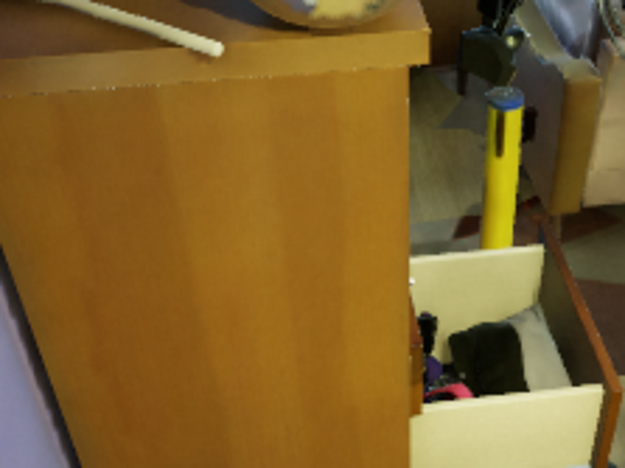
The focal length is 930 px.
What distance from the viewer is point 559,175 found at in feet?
8.445

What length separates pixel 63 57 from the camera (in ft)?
2.586

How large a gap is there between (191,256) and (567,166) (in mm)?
1839

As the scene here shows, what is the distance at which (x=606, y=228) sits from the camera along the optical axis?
287.9 centimetres

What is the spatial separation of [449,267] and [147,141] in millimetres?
663

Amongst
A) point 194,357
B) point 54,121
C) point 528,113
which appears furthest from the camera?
point 528,113

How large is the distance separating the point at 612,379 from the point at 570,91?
1388 mm

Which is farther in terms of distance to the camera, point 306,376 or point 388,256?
point 306,376

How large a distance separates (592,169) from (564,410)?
1.564 meters

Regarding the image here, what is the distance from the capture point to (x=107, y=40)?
2.639 ft

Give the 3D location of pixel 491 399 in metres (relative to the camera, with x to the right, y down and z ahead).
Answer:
(0.227, 0.210, 1.156)

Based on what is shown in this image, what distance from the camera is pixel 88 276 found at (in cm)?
93.2

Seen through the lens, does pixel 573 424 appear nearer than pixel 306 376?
No

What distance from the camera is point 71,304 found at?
0.953m

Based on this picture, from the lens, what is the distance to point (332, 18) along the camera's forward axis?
76.0cm

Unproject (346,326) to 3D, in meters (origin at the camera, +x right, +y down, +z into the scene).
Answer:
(0.037, 0.100, 1.002)

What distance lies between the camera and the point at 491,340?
1.346m
